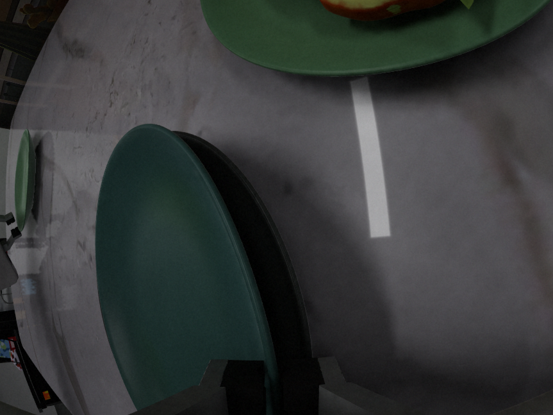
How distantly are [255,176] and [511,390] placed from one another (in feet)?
0.433

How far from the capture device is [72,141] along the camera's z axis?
0.295 m

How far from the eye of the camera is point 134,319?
7.17 inches

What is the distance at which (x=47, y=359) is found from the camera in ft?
1.466

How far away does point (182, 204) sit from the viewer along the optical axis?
4.97 inches

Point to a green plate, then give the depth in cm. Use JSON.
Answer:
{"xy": [23, 203], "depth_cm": 46.7}

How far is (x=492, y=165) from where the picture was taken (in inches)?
3.24

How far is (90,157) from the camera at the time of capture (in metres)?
0.256

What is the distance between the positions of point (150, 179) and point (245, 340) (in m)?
0.088

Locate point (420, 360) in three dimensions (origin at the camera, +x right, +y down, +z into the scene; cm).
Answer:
(5.0, 5.3, 9.3)

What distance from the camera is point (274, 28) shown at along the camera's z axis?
11.7cm

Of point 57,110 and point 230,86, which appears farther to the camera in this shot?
point 57,110

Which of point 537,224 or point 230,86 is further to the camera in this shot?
point 230,86

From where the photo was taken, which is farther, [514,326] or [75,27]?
[75,27]

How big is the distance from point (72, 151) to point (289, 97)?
28.0 centimetres

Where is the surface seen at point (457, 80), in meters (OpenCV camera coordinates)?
(0.060, -0.043, 0.088)

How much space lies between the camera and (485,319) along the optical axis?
0.268 ft

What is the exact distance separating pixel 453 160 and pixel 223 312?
0.096 m
